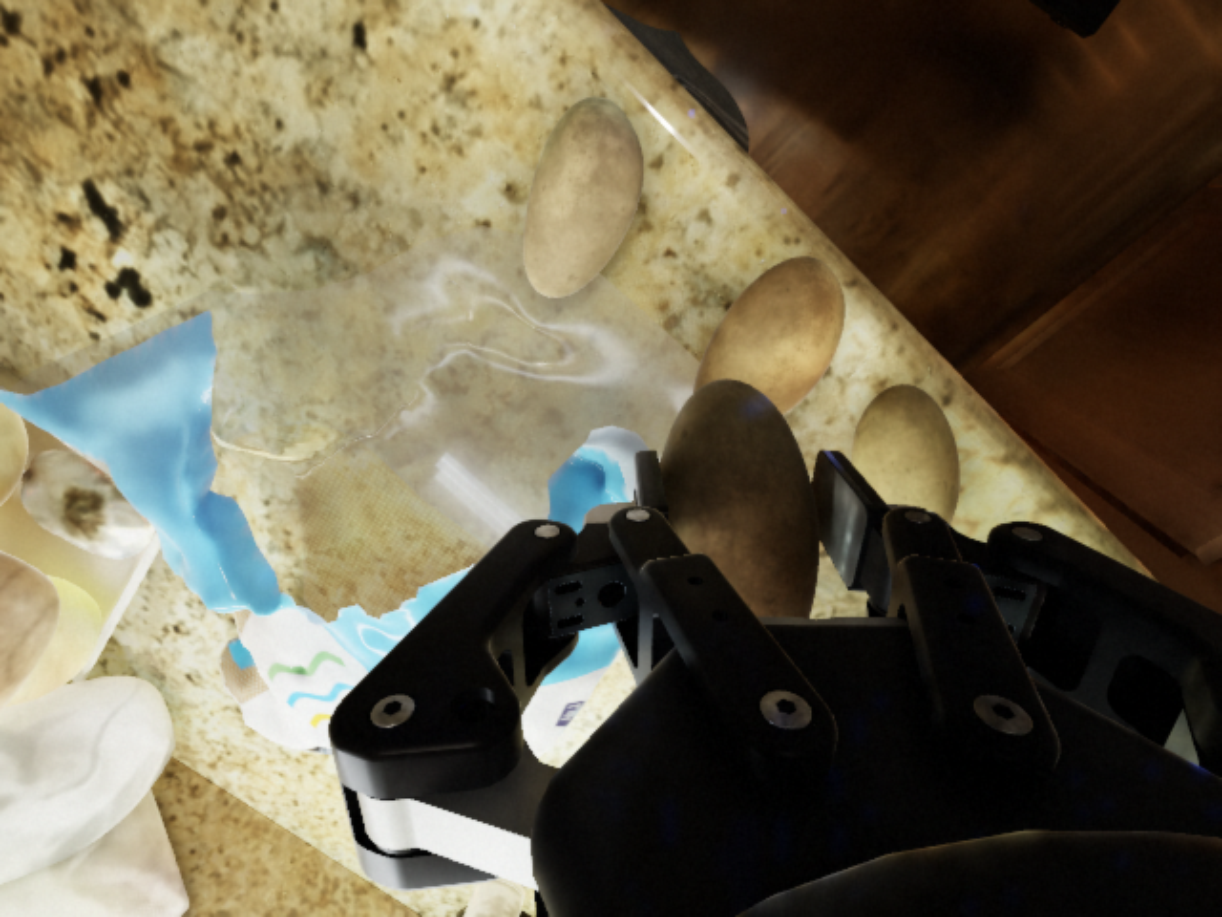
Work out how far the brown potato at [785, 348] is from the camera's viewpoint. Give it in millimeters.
I'd estimate 252 mm.

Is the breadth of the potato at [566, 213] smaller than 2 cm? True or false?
false

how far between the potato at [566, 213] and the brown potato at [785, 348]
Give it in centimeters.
About 10.8 cm.

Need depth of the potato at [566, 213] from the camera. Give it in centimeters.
Maybe 24.9 cm.

